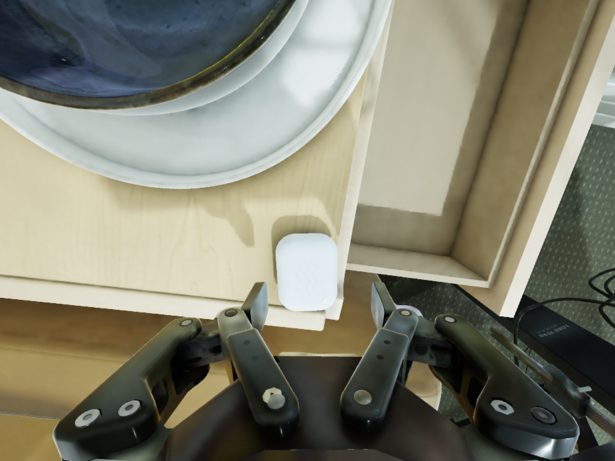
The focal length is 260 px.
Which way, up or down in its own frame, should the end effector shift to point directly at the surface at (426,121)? up
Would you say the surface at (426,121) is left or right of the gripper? right
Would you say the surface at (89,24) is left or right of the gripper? left
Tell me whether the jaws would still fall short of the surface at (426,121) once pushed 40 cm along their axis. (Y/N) N
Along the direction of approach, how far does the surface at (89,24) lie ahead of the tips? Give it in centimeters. 1.1 cm
